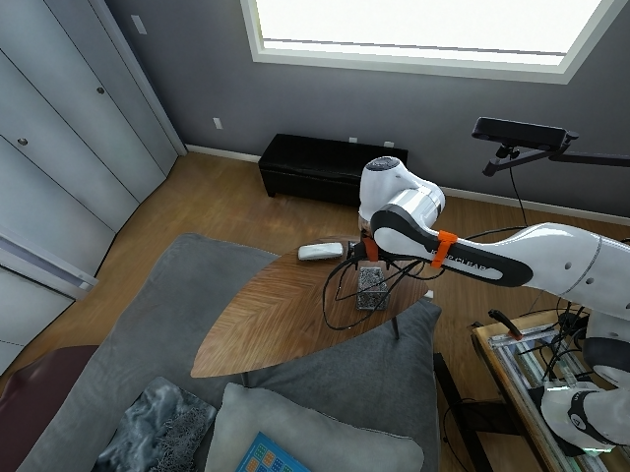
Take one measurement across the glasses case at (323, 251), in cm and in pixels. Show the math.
True size ≈ 16.5 cm
Opposite edges: (298, 254), (343, 249)
Size in the image = √((343 − 298)² + (254 − 249)²) = 45 px
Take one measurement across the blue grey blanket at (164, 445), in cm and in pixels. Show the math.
True size ≈ 32.9 cm
Opposite edges: (120, 420), (192, 462)
Size in the image = √((192 − 120)² + (462 − 420)²) = 83 px
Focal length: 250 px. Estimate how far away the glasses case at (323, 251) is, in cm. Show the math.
Depth = focal length × true size / size in the image = 250 × 16.5 / 45 = 91.7 cm
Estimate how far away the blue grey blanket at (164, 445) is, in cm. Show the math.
Depth = focal length × true size / size in the image = 250 × 32.9 / 83 = 99.1 cm
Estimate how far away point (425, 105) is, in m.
1.83
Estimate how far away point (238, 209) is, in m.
2.40
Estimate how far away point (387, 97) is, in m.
1.86
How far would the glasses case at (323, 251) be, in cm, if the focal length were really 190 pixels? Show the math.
Depth = focal length × true size / size in the image = 190 × 16.5 / 45 = 69.7 cm
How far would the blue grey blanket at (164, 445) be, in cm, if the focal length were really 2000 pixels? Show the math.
Depth = focal length × true size / size in the image = 2000 × 32.9 / 83 = 792.8 cm
